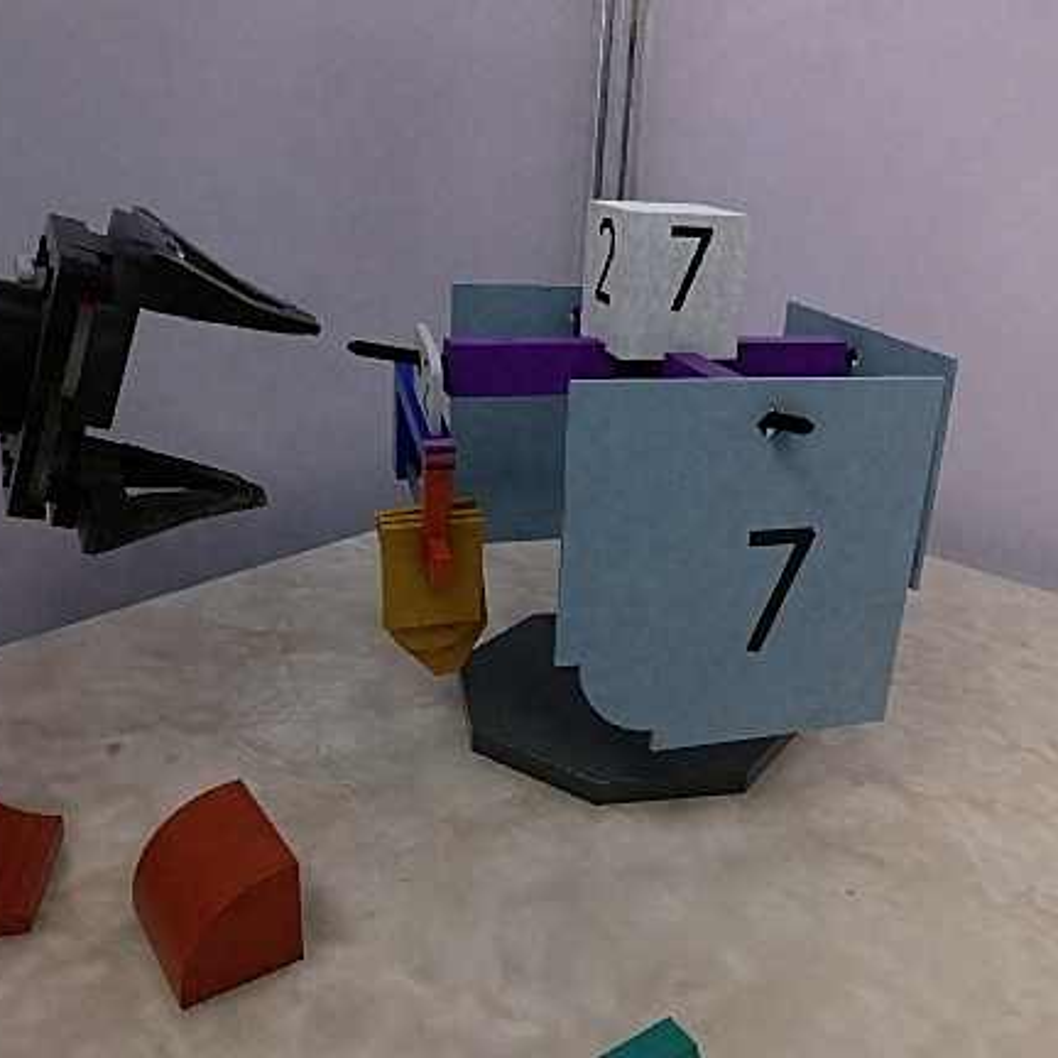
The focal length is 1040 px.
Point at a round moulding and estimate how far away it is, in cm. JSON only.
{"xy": [231, 860], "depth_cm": 33.5}
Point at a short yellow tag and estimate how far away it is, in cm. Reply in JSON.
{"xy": [407, 591], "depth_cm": 43.8}
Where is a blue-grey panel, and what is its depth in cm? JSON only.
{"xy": [684, 503], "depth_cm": 36.0}
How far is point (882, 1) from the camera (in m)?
0.707
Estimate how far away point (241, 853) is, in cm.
33.7
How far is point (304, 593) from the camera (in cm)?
61.1
